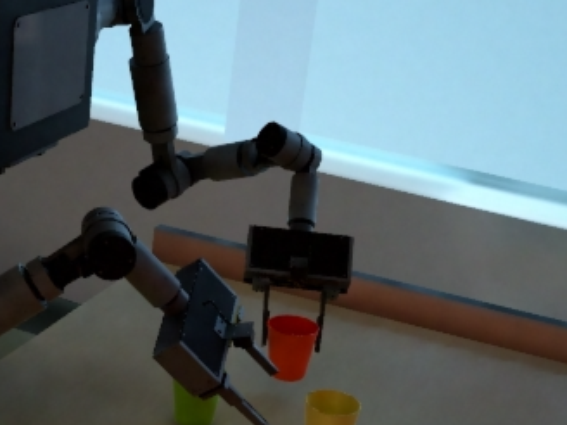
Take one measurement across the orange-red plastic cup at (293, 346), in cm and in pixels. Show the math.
Physical span ≈ 10.3 cm
Endpoints: (293, 316), (293, 381)
Apparent span = 381 − 316 = 65 px
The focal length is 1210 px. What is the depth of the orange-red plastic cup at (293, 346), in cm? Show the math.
Depth = focal length × physical span / apparent span = 1210 × 10.3 / 65 = 191.7 cm
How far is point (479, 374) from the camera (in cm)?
198.6
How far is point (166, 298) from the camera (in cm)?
142.9
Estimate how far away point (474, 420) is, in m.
1.830
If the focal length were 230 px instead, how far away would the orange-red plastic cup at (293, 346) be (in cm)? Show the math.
Depth = focal length × physical span / apparent span = 230 × 10.3 / 65 = 36.4 cm
